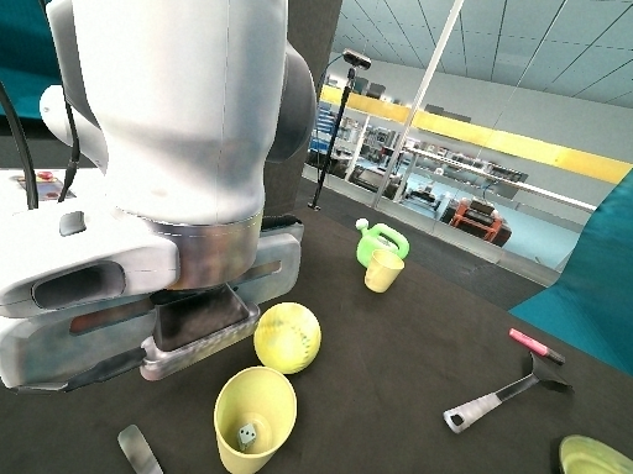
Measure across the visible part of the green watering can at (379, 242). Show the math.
Real size ≈ 12.3 cm
Edges: (358, 243), (406, 241)
Size in the image = √((406 − 358)² + (243 − 241)²) = 48 px
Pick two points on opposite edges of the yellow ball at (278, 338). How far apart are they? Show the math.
Real size ≈ 8.6 cm
Edges: (254, 338), (320, 338)
Size in the image = 320 − 254 = 66 px
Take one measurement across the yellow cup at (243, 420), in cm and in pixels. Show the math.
Real size ≈ 7.2 cm
Edges: (214, 420), (295, 420)
Size in the image = 295 − 214 = 81 px
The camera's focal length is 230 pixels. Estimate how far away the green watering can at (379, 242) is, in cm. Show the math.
Depth = focal length × real size ÷ size in the image = 230 × 12.3 ÷ 48 = 58.9 cm
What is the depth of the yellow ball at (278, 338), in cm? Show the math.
Depth = focal length × real size ÷ size in the image = 230 × 8.6 ÷ 66 = 30.0 cm
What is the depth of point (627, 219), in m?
0.77
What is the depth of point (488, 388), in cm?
40.6
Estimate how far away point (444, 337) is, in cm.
48.4
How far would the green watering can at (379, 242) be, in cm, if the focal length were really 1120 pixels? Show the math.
Depth = focal length × real size ÷ size in the image = 1120 × 12.3 ÷ 48 = 287.0 cm
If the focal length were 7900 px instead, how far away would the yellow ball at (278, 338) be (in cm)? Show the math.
Depth = focal length × real size ÷ size in the image = 7900 × 8.6 ÷ 66 = 1029.4 cm
